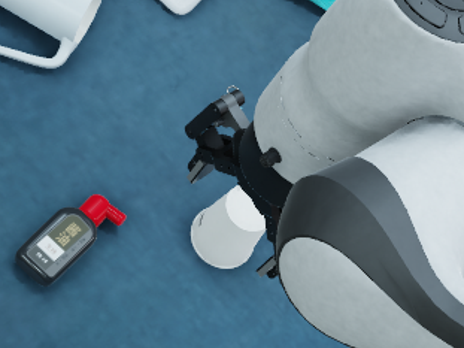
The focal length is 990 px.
The longest visible dimension of the black bottle at (60, 233) is 8.1 cm.
The black bottle at (60, 233) is approximately 4.9 cm in width.
